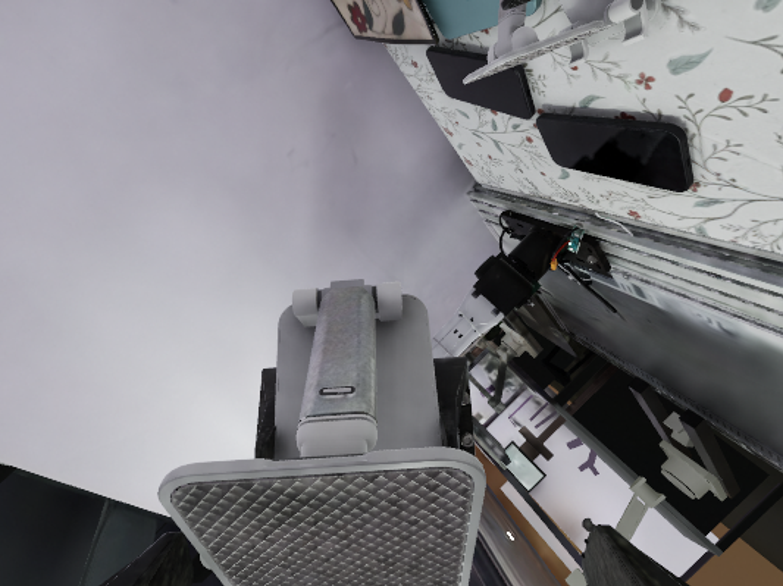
Input: In the wrist cam, what up/down offset separates the end effector's pointing axis from the black phone @ (660, 157)? Answer in mm. Answer in a sentence.
Output: Measured in the wrist cam image, the black phone @ (660, 157)'s vertical distance from the end effector's aim line is 79mm up.
Input: Could you work out how far sideways the hand has to go to line up with the black phone @ (660, 157)? Answer in mm. Answer in a sentence.
Output: Measured sideways from the fingers, the position of the black phone @ (660, 157) is 228mm right.
Input: lateral delta fingertips to the surface at (730, 15)
Answer in mm. Answer in a sentence.
Output: To be in line with the surface at (730, 15), the fingertips should slide 194mm right.
Input: Are my finger tips less than 240mm off from the surface at (780, 229)?
Output: No.
Input: What lateral offset do the fingertips have to make up to be aligned with the surface at (757, 203)? Answer in mm. Answer in a sentence.
Output: To be in line with the surface at (757, 203), the fingertips should slide 285mm right.
Input: How far does the arm still need to advance before the fingertips are even with the black phone @ (660, 157)? Answer in mm. Answer in a sentence.
Output: Looking down the gripper's axis, the fingertips are behind the black phone @ (660, 157) by 281mm.
Input: Give me the range from the camera to the surface at (730, 15). Answer in mm. Answer in a sentence.
Output: The depth of the surface at (730, 15) is 220mm.
